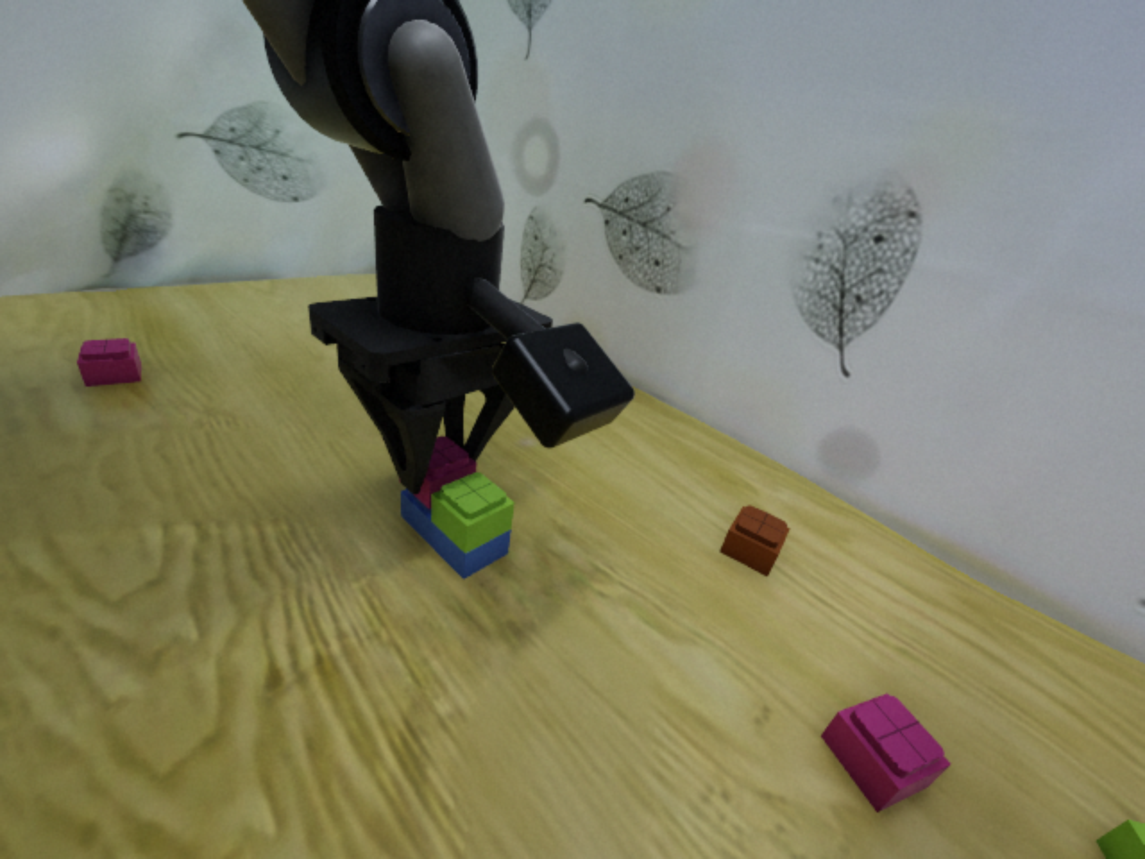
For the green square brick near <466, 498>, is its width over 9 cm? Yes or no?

no

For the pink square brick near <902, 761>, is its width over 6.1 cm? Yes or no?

no

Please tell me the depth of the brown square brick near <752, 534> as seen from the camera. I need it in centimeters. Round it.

31 cm

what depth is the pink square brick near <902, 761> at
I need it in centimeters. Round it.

20 cm

